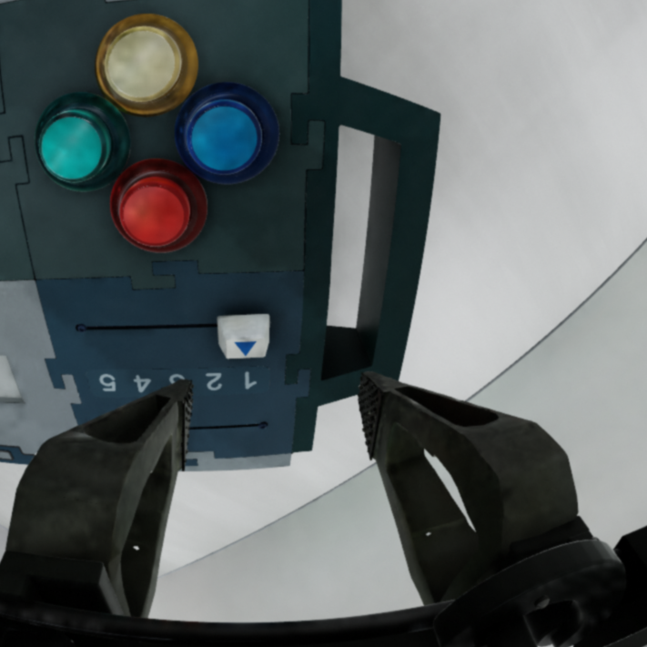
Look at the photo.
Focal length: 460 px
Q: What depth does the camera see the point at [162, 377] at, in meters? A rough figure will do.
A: It's 0.18m away.
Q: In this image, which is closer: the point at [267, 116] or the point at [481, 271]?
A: The point at [267, 116], I think.
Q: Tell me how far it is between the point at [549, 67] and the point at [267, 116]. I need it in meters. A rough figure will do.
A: About 0.20m, straight-line.
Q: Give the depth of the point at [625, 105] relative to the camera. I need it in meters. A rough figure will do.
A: The point at [625, 105] sits about 0.25m away.
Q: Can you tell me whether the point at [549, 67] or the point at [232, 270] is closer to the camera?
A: Looks like the point at [232, 270].
